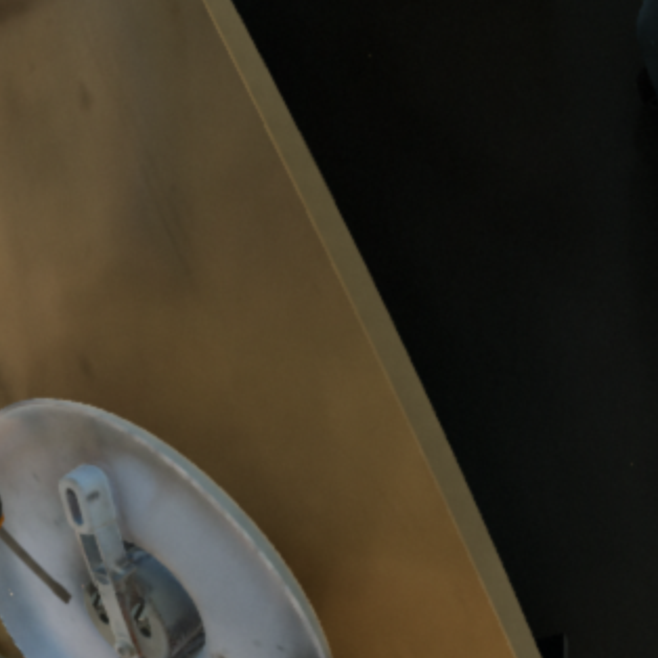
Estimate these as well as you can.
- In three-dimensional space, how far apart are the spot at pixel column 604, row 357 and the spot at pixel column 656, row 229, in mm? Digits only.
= 221
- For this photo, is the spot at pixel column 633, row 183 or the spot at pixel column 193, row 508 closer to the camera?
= spot at pixel column 193, row 508
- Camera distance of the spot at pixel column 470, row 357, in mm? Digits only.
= 871
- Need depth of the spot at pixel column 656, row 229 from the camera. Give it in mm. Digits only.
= 729
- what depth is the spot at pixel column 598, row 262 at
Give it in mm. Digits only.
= 772
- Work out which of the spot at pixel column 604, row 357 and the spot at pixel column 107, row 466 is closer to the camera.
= spot at pixel column 107, row 466
